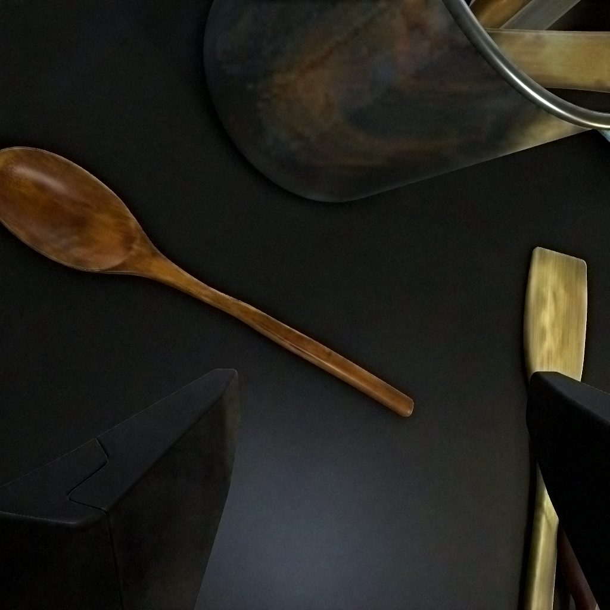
- What's the distance from the claw tips to the small brown wooden spoon located at (41, 212)?
- Around 18.7 cm.
- What's the distance from the claw tips to the light wooden spatula located at (553, 313)?
- Around 30.9 cm.
- What's the distance from the claw tips to the point at (528, 90)?
- Around 10.1 cm.
- What's the distance from the claw tips to the point at (33, 111)?
- Around 21.3 cm.
- What's the distance from the claw tips to the point at (361, 569)?
- Around 23.9 cm.
